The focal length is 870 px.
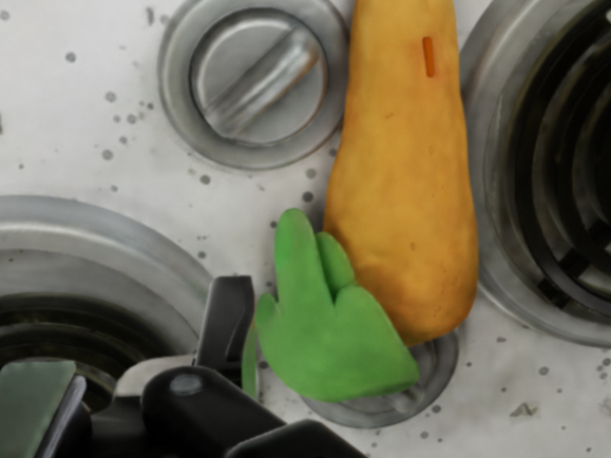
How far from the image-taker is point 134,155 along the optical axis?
0.240 meters

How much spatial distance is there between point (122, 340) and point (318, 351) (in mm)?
54

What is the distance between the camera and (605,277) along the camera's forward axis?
26.8 cm

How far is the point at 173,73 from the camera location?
0.741 feet

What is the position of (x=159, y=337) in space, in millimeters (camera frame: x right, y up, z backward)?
(-41, -31, -248)

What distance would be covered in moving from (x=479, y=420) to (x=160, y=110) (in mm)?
146

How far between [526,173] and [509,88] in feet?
0.079

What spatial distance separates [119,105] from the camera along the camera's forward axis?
0.233 metres

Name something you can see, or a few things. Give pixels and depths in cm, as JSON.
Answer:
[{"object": "carrot toy", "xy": [331, 302], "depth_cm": 22.6}, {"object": "hob knob", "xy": [279, 88], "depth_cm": 21.6}]

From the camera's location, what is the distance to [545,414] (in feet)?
0.962

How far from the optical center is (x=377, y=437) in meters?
0.288

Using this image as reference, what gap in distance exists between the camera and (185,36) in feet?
0.730

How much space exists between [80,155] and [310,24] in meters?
0.072

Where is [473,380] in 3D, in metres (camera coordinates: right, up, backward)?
(0.054, -0.049, -0.284)

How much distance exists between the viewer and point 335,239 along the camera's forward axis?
227mm

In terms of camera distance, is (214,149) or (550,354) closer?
(214,149)

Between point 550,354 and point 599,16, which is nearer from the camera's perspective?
point 599,16

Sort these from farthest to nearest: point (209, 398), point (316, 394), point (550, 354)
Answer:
1. point (550, 354)
2. point (316, 394)
3. point (209, 398)
